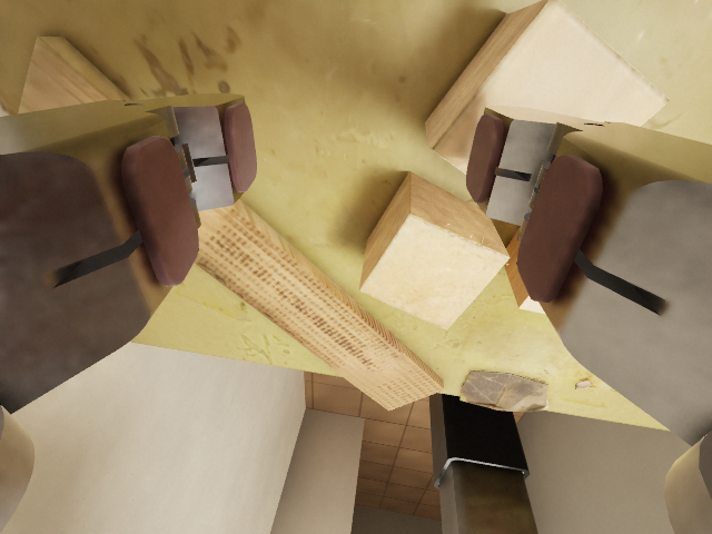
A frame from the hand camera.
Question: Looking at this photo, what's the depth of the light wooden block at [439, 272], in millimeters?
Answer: ~220 mm

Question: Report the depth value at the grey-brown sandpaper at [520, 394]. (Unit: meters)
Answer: ~0.402 m

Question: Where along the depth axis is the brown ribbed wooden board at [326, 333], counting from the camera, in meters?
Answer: ~0.365 m

